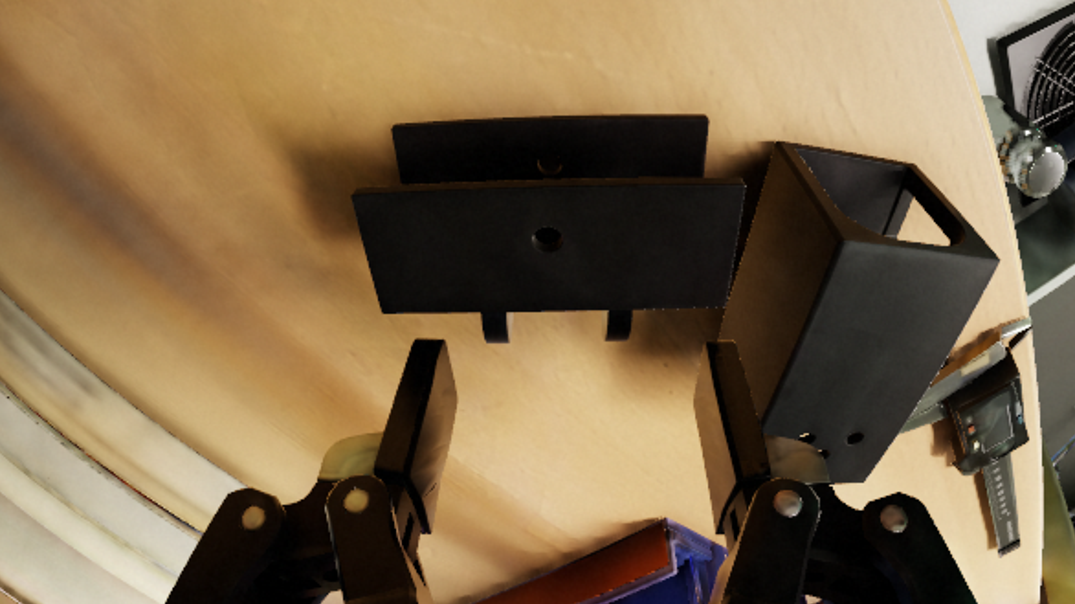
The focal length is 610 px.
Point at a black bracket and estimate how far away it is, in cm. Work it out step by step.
Position in the image: (639, 246)
Edges: (359, 231), (738, 225)
Apparent size = sqrt((738 - 359)^2 + (231 - 225)^2) = 379 px
Actual size ≈ 7.5 cm
Depth = focal length * actual size / apparent size = 610 * 7.5 / 379 = 12.1 cm
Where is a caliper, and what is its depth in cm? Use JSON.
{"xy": [997, 379], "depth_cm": 18.6}
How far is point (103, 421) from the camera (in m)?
0.18
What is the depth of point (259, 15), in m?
0.12
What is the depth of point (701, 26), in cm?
12.8
